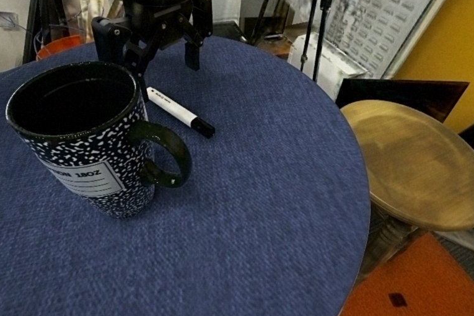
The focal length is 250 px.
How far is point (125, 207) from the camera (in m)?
0.246
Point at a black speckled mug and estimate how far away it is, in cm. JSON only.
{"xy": [56, 104], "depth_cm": 21.3}
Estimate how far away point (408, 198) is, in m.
0.478
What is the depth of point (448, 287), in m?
0.910
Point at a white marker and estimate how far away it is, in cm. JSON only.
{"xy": [179, 115], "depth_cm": 37.2}
